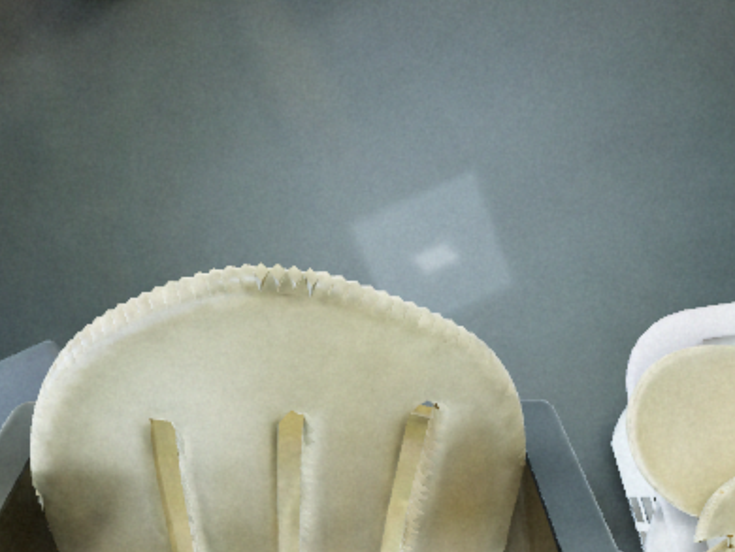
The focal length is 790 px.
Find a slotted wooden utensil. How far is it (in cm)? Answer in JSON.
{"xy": [121, 549], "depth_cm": 10.1}
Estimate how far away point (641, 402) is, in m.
0.26
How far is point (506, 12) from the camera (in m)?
0.45
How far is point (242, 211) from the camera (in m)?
0.43
